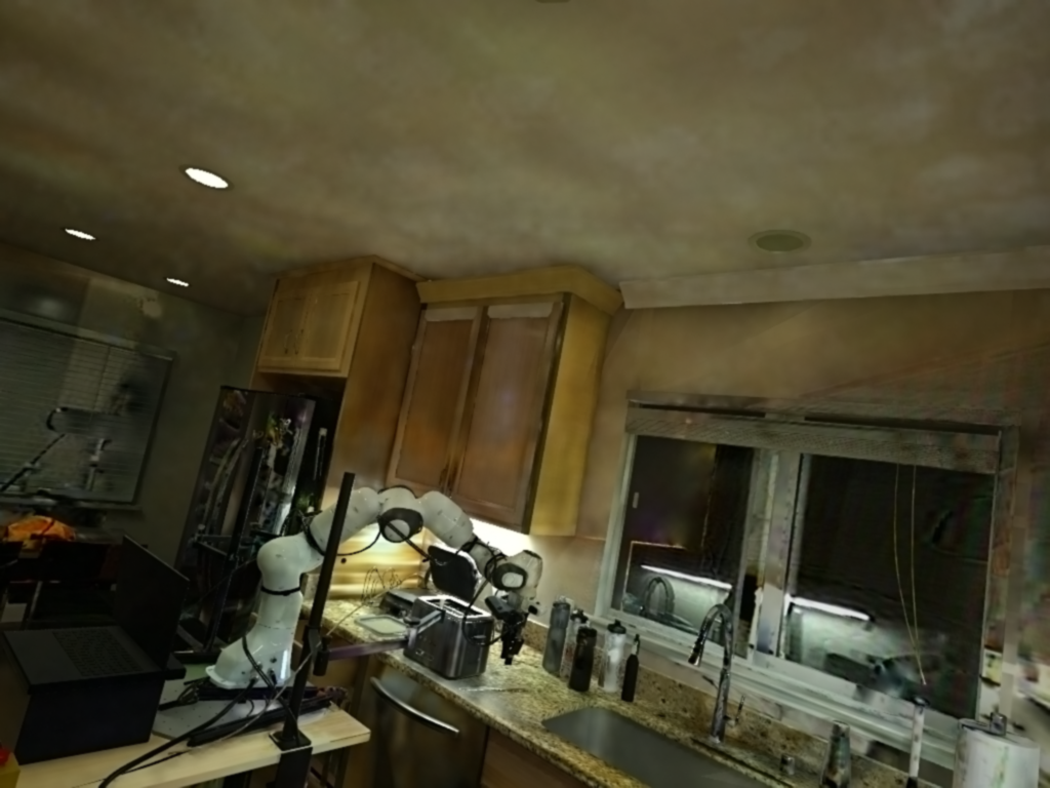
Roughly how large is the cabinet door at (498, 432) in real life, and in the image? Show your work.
True size ≈ 86.0 cm
Endpoints: (483, 515), (522, 303)
Size in the image = sqrt((522 - 483)^2 + (515 - 303)^2) = 216 px
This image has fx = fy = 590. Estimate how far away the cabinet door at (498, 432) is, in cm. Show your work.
Distance = focal length * true size / size in the image = 590 * 86.0 / 216 = 234.9 cm
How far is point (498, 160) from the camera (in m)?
1.634
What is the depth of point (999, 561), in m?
1.531
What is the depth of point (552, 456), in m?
2.268
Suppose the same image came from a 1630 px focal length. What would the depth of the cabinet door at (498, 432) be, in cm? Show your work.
Distance = focal length * true size / size in the image = 1630 * 86.0 / 216 = 649.0 cm
